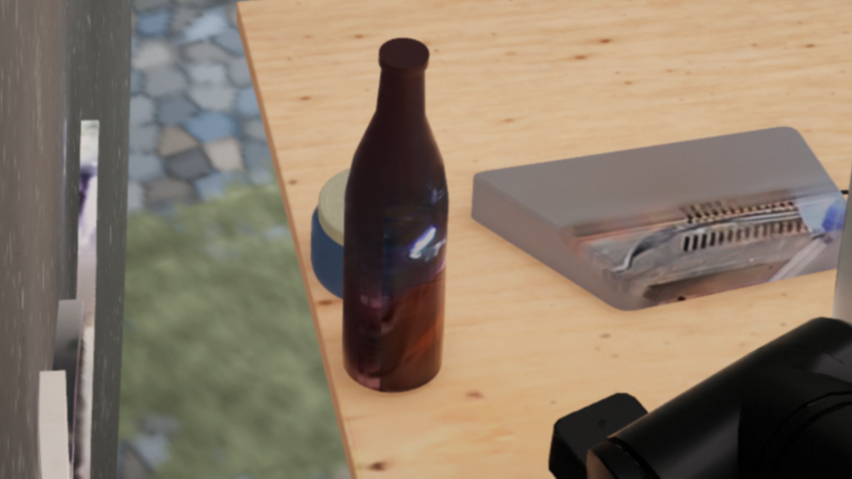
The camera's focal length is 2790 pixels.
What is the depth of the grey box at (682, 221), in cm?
176.5
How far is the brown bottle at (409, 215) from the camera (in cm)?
158.3
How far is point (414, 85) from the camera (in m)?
1.535
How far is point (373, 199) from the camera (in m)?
1.568
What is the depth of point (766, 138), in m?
1.814
